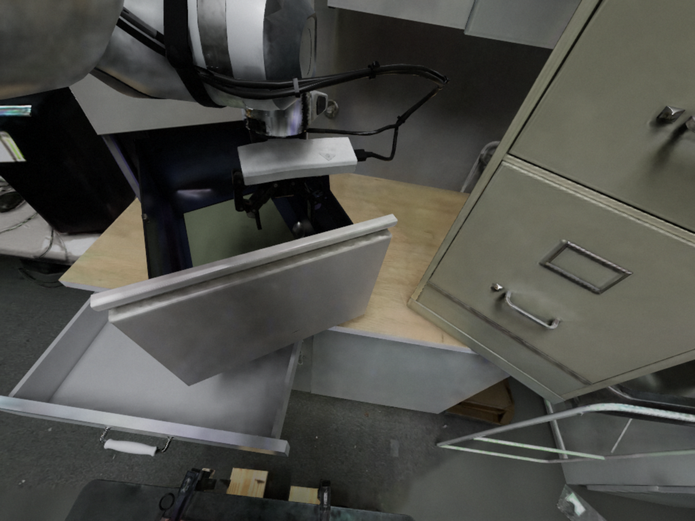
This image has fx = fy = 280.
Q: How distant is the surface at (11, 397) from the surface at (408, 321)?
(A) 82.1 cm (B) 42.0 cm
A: A
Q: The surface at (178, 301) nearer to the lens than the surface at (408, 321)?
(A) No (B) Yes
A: B
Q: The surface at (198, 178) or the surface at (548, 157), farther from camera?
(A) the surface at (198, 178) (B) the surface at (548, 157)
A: A
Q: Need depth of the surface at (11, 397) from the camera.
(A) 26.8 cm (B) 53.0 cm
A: B
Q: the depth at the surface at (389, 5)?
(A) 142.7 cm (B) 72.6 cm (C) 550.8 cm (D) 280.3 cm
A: B
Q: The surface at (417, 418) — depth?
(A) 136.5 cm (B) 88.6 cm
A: A
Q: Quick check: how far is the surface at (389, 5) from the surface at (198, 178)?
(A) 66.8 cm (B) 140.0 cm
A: A
